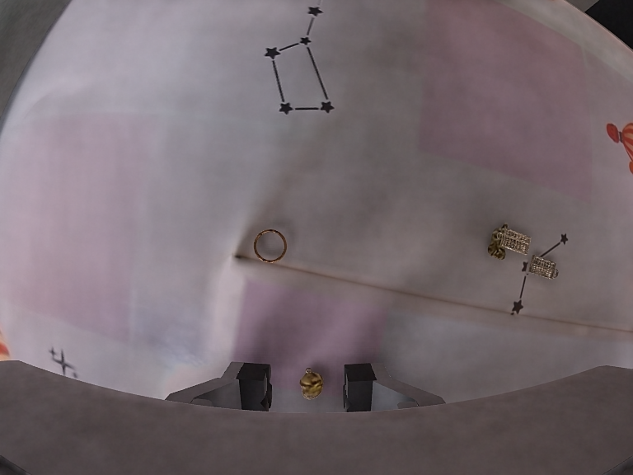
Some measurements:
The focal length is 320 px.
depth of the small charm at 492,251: 0.117m
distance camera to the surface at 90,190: 0.115m
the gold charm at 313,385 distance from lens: 0.115m
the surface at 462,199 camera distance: 0.118m
